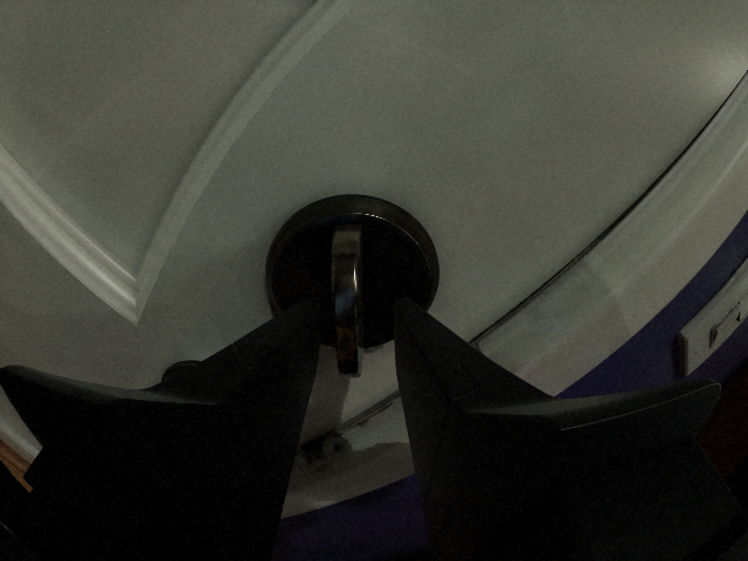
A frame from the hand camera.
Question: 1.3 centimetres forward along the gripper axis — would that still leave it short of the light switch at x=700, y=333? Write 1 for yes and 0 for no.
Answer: 1

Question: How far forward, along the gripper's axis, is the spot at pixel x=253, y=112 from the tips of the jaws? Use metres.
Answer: 0.02 metres

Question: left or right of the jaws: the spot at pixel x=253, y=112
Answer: left

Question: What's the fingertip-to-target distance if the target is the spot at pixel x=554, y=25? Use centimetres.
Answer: 11 centimetres

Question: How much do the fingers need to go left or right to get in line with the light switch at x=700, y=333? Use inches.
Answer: right 9 inches

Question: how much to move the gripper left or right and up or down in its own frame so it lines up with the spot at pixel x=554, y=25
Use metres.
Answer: right 0.06 metres, up 0.09 metres

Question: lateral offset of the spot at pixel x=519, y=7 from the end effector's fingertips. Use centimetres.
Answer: right 5 centimetres

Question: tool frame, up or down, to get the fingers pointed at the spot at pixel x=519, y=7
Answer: up

